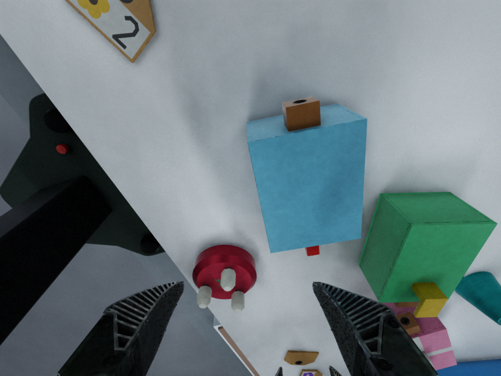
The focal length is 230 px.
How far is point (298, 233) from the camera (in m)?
0.197
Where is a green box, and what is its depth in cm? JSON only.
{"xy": [435, 250], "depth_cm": 21.2}
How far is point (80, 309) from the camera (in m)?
1.549
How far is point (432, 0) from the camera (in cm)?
16.6
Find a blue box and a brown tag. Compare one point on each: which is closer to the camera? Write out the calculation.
Blue box: pixel (319, 158), depth ≈ 16.4 cm
Brown tag: pixel (307, 358), depth ≈ 40.3 cm
Comparison: 16.4 < 40.3
Answer: blue box
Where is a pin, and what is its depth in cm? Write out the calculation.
Pixel: (227, 280)
Opposite edges: (227, 291), (228, 267)
Size in pixels = √((228 - 227)² + (291 - 267)²) = 24 px
True size ≈ 2.3 cm
Distance = focal length × true size / size in pixels = 230 × 2.3 / 24 = 22.0 cm
